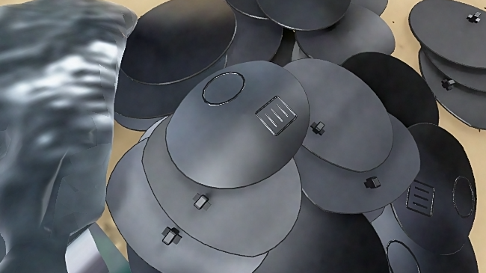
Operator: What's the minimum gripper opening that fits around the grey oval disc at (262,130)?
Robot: 70 millimeters
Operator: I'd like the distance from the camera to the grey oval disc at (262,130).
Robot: 92 millimeters
